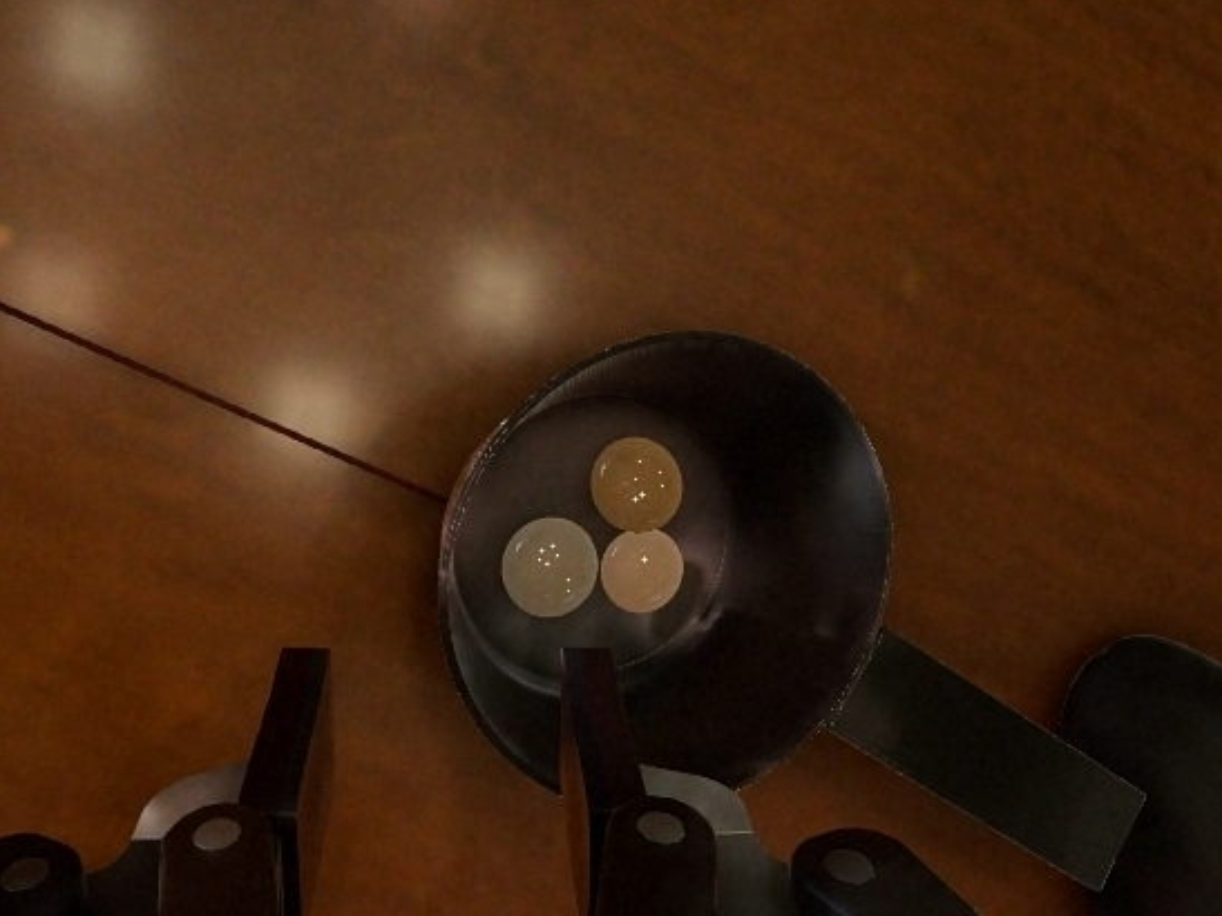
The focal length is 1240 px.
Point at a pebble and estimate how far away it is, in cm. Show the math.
Position in the image: (642, 465)
Endpoints: (636, 437), (636, 533)
Apparent span = 533 − 437 = 96 px
Actual span ≈ 2.0 cm
Depth = focal length × actual span ÷ apparent span = 1240 × 2.0 ÷ 96 = 25.8 cm
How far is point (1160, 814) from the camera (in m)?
0.27
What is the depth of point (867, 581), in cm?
24.0
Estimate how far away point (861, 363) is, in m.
0.28
